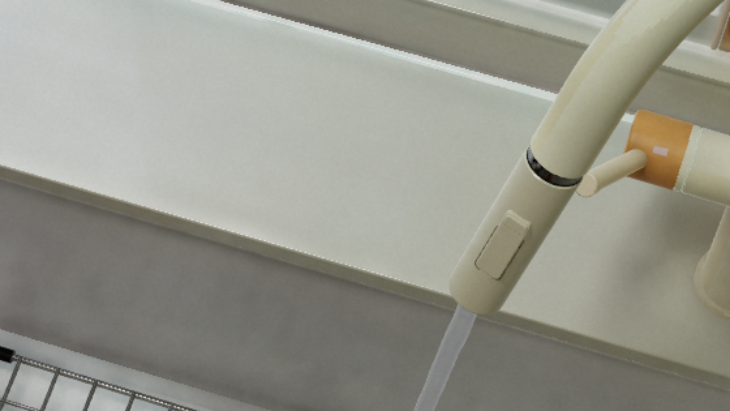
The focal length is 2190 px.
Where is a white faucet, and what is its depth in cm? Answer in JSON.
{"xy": [628, 60], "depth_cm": 87.6}
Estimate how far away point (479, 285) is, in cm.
97.4
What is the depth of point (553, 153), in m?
0.913
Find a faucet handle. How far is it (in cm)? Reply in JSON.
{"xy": [669, 136], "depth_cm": 117.4}
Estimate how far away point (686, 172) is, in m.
1.173
